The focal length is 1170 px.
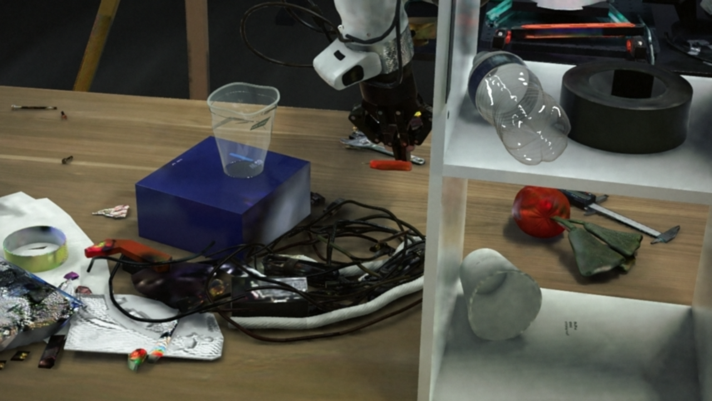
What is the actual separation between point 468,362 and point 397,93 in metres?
0.399

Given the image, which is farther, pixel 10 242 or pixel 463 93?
pixel 10 242

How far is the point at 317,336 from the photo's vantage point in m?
1.388

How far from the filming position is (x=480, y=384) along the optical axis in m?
1.288

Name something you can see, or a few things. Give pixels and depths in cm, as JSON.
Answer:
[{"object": "white cylinder", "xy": [495, 300], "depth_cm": 143.8}, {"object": "thick round ring", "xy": [662, 96], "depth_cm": 113.0}, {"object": "clear cup", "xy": [239, 150], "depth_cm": 156.6}, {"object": "clear water bottle", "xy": [529, 127], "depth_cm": 106.9}]

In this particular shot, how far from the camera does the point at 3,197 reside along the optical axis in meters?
1.694

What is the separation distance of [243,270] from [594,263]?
0.454 m

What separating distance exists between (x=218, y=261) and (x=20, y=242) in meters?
0.279

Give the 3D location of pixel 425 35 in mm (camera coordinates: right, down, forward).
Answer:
(94, -222, 1574)

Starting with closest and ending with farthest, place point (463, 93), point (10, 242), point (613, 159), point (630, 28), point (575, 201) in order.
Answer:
1. point (613, 159)
2. point (463, 93)
3. point (10, 242)
4. point (575, 201)
5. point (630, 28)

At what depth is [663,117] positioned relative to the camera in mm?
1109

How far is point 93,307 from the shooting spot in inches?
56.07

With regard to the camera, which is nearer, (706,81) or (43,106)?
(706,81)

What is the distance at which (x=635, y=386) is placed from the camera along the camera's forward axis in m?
1.291

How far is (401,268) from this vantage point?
4.944ft

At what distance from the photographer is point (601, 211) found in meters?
1.683

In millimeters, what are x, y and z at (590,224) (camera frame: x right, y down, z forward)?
(317, 33, 1578)

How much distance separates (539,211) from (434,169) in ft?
1.689
